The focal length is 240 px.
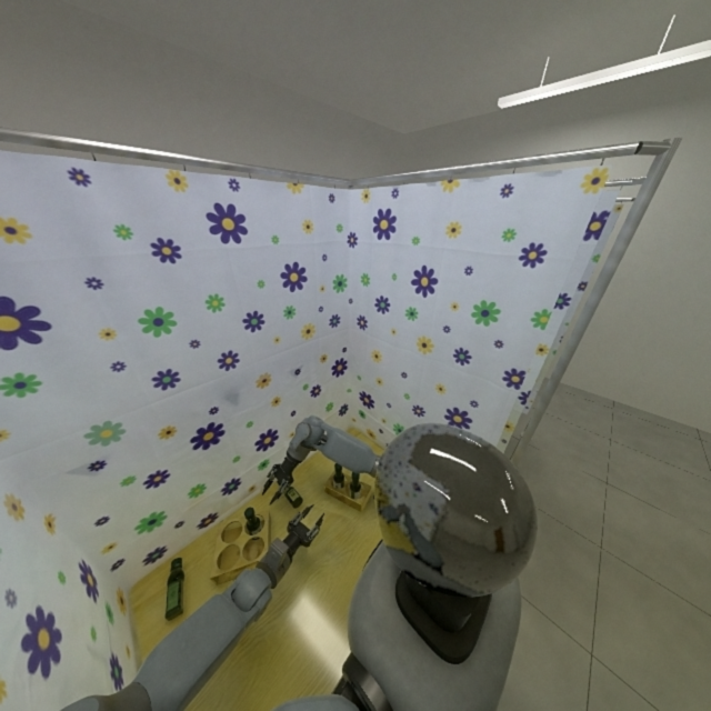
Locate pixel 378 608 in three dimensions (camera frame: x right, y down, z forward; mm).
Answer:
(31, 346, 335)

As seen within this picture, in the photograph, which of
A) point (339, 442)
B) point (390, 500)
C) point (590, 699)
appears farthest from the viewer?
point (590, 699)

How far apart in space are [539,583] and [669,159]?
1.933m

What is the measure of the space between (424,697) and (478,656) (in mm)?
77

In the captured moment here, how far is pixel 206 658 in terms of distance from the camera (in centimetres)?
43.7

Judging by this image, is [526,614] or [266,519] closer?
[266,519]

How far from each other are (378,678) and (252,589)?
42.1 centimetres

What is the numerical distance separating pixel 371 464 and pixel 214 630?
509 millimetres

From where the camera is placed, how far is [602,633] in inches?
47.36

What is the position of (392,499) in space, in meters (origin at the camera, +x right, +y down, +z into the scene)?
(0.040, 0.154, 0.261)

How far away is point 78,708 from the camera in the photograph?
0.327 metres

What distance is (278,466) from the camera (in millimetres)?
890

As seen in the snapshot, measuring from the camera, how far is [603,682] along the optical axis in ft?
3.528

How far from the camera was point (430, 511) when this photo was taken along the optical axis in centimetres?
22.7

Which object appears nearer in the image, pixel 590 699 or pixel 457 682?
pixel 457 682

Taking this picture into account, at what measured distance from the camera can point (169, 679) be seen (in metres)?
0.396

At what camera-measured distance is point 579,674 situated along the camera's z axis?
3.587 feet
